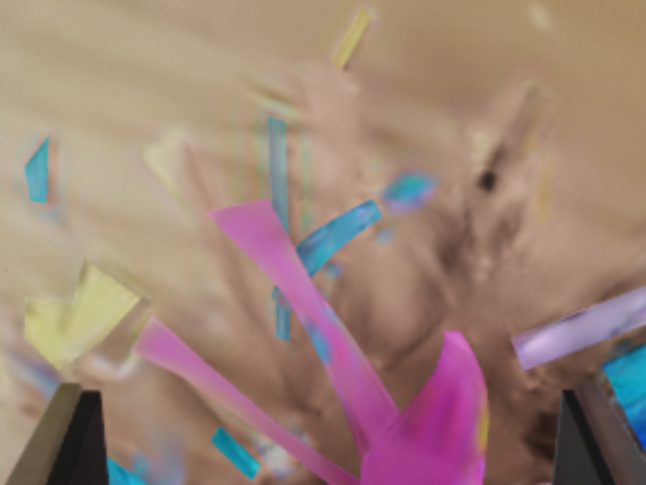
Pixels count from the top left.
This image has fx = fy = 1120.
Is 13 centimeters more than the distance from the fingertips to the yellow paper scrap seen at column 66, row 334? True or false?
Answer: true
